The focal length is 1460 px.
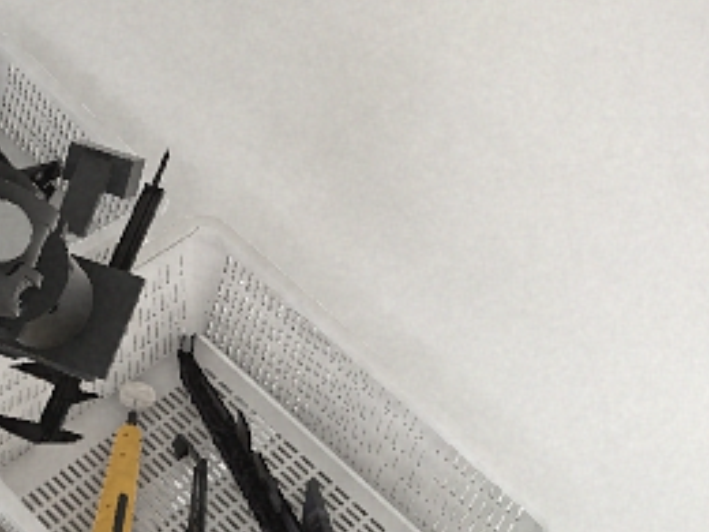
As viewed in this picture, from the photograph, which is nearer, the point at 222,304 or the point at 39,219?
the point at 39,219

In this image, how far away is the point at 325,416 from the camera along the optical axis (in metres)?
1.15

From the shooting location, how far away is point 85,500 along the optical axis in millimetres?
1089

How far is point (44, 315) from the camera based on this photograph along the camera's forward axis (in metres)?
0.79

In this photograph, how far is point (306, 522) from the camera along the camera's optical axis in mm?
1078

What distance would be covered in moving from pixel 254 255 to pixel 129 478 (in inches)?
7.70

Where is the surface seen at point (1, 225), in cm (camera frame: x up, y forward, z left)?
(2.0, 70.0, 17.2)

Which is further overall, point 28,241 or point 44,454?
point 44,454

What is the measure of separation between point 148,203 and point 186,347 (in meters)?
0.19

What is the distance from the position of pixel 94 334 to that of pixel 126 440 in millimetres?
272

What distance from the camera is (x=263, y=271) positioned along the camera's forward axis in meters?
1.12

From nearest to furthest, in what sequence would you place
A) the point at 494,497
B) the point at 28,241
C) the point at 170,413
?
the point at 28,241 → the point at 494,497 → the point at 170,413

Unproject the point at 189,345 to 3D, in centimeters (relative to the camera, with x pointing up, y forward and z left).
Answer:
(-6.4, 117.6, 13.4)

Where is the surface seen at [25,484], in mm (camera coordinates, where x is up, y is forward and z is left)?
(-165, 1090, 248)

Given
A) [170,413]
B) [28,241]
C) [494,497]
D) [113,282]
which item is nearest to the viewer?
[28,241]

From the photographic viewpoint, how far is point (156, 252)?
3.650ft

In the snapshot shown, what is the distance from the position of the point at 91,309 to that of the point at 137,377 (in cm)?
32.3

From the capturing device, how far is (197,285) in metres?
1.17

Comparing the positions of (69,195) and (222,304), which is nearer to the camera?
(69,195)

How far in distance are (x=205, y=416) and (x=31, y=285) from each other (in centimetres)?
39.5

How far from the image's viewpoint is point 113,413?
114.3 centimetres

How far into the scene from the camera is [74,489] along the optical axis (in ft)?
3.59

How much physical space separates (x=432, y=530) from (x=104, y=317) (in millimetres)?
377
